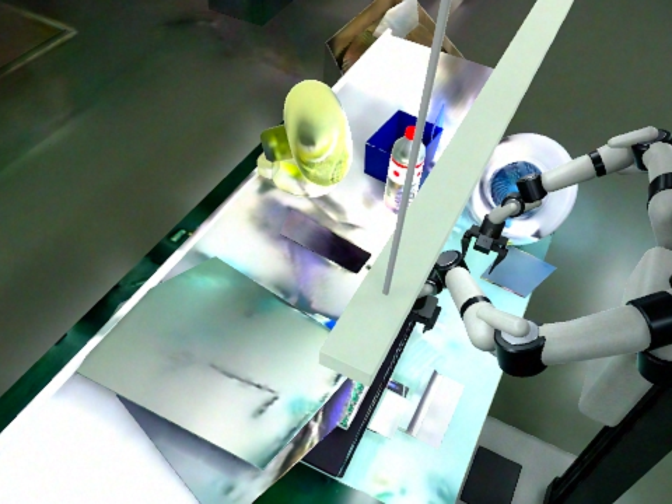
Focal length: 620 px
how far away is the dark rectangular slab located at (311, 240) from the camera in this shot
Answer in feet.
4.2 ft.
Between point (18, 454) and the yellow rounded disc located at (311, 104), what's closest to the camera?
Point (18, 454).
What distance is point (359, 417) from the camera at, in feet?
4.7 ft.
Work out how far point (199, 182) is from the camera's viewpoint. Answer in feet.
10.1 ft.
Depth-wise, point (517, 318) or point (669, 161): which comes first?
Point (517, 318).
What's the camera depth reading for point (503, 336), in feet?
3.4 ft.
